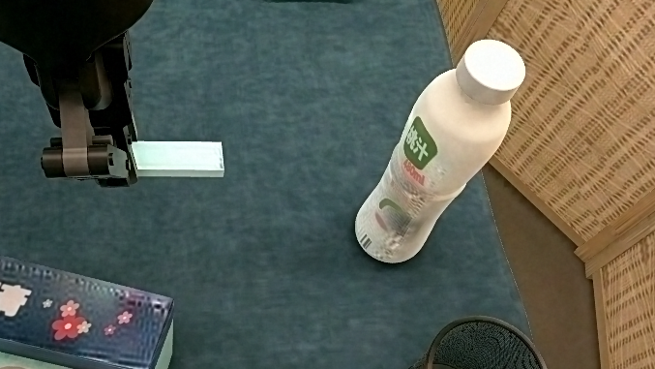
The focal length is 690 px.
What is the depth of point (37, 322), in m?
0.409
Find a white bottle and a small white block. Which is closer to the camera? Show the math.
White bottle: pixel (426, 170), depth ≈ 48.6 cm
Small white block: pixel (159, 163), depth ≈ 37.3 cm
Compare the depths: 37.3 < 48.6
Closer to the camera: small white block
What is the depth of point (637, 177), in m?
1.315
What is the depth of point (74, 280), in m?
0.424
